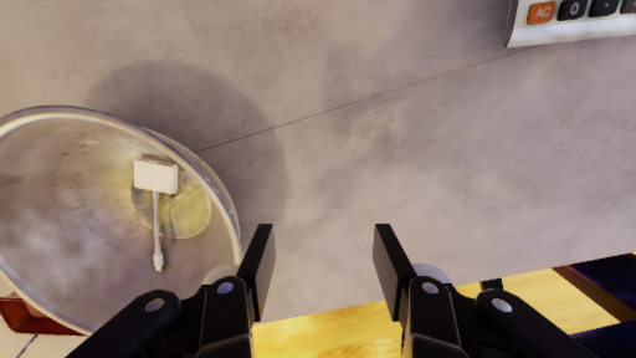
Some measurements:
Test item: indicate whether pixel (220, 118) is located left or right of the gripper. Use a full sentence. The side of the gripper that pixel (220, 118) is on is the left.
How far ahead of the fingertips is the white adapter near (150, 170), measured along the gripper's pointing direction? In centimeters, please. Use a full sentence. Looking down the gripper's axis, the fingertips are behind the white adapter near (150, 170) by 9.9 centimeters.
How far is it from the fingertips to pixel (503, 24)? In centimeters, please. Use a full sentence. Pixel (503, 24) sits 20.8 centimeters from the gripper's fingertips.
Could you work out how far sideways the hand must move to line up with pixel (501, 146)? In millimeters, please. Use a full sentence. Taken left-right from the claw, pixel (501, 146) is located 158 millimeters to the right.
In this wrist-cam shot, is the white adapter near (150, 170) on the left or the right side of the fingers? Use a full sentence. To reach the white adapter near (150, 170), the hand has to go left.
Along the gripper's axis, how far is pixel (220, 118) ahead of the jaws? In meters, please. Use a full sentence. Along the gripper's pointing direction, pixel (220, 118) lies ahead of the fingertips by 0.112 meters.
